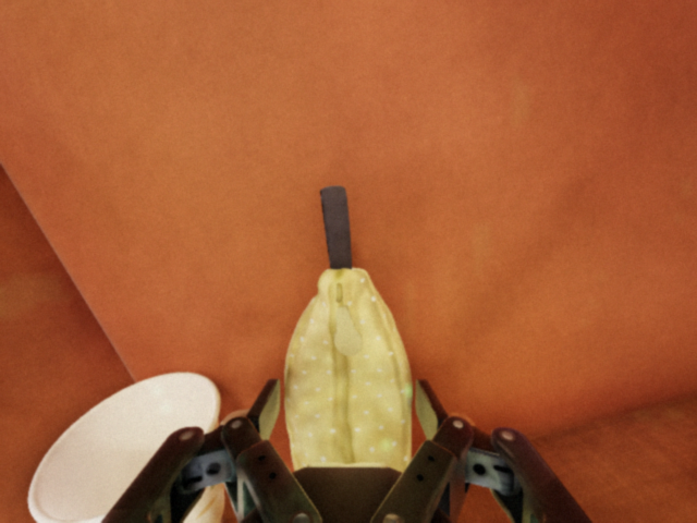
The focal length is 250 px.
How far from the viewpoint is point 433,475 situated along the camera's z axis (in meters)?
0.082

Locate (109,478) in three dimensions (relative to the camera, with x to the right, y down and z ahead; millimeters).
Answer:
(-163, 148, 169)

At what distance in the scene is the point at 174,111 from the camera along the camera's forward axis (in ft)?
0.480

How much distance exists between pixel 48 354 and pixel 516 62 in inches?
13.57

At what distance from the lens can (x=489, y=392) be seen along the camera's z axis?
0.191 meters

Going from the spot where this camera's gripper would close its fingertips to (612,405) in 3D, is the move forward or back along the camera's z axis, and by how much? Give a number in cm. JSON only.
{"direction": "forward", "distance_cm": 2.7}

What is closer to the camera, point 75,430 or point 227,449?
point 227,449

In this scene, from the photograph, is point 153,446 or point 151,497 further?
point 153,446

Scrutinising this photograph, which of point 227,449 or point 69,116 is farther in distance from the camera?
point 69,116

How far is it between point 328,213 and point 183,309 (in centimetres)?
14.3

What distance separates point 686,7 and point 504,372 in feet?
0.783

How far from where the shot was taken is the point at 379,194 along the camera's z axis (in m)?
0.156

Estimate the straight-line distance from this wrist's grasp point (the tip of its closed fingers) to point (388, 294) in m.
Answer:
0.066

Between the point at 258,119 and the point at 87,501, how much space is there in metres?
0.254

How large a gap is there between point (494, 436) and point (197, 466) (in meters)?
0.124

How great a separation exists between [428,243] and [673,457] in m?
0.216

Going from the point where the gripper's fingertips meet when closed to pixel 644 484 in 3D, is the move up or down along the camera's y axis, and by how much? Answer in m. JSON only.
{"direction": "down", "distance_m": 0.058}

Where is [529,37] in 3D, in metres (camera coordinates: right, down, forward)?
(0.101, -0.124, 0.137)

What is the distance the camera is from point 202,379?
0.186 metres

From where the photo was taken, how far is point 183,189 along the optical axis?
15.7 centimetres

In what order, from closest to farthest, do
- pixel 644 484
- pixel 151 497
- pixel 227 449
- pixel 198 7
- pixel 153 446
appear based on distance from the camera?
pixel 151 497, pixel 227 449, pixel 198 7, pixel 644 484, pixel 153 446

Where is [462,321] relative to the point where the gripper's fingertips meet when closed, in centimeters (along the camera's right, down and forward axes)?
(8.1, -3.9, 0.6)

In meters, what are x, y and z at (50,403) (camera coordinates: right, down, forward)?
(-0.192, 0.092, 0.160)

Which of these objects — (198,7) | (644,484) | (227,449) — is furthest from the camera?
(644,484)

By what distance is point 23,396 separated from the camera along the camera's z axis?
14.9cm

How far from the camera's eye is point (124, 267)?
0.172 meters

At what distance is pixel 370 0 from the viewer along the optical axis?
0.437 feet
